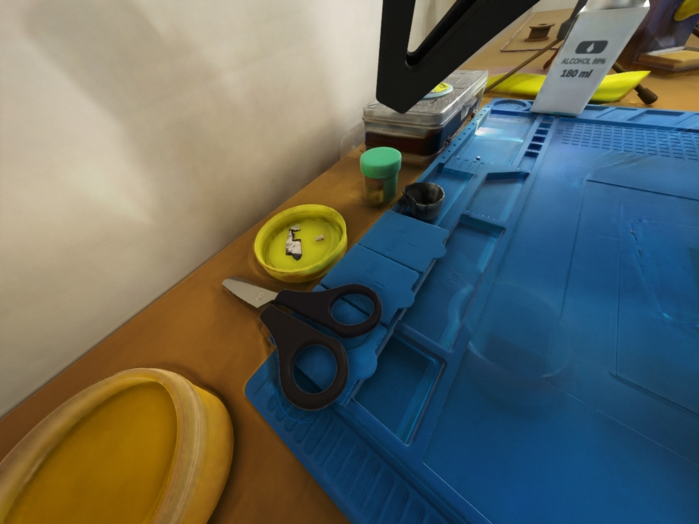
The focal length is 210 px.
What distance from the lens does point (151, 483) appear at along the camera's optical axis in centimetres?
7.2

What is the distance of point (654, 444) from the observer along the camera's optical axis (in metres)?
0.081

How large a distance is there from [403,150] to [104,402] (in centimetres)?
28.3

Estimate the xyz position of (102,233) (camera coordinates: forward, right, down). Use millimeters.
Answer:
(128, -153, -18)

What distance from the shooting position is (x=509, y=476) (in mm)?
81

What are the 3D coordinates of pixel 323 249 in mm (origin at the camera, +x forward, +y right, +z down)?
(167, -21, -10)

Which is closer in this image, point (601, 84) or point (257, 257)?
point (257, 257)

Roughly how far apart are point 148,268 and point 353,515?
0.193 metres

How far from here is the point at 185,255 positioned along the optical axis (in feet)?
0.562

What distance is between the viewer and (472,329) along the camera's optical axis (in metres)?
0.110

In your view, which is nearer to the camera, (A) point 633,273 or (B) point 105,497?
(B) point 105,497

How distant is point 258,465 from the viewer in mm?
93

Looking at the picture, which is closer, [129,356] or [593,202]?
[129,356]

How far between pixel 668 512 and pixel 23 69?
11.96 inches

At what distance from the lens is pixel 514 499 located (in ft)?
0.253

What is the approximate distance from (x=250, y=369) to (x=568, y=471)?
0.148 m

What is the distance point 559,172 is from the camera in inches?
7.51

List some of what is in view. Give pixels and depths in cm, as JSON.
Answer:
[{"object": "yellow lid", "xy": [314, 268], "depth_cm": 14.2}, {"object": "ring light", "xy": [563, 28], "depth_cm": 27.0}, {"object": "white bottle", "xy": [569, 90], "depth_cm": 23.1}, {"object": "black handled scissors", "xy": [291, 344], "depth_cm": 9.8}, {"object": "small jar", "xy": [379, 192], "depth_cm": 18.4}]
